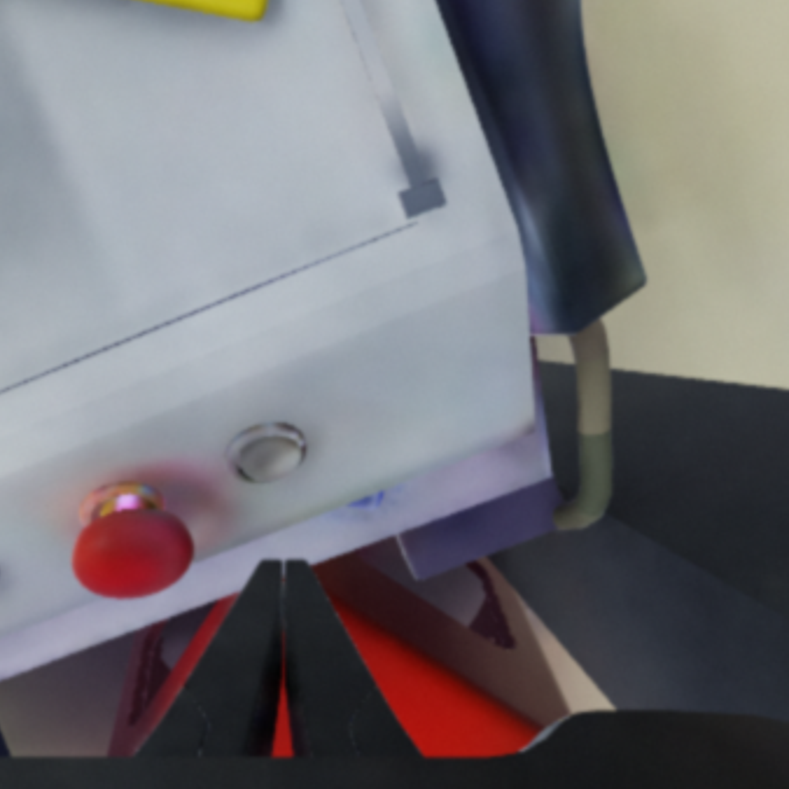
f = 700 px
Robot, how far forward along the tool axis is the spot at (59, 563) from your fingertips, in cm?
3.9
Sideways distance, fingertips to the spot at (633, 484), in cm? Count right as positive.
15.7
What is the lateral distance, with direction, from the gripper tips to the red stop button at (101, 554), in cm? Positive means right.
-4.0
The red stop button at (101, 554) — how far ahead of the fingertips along the approach axis, in cm?
1.9
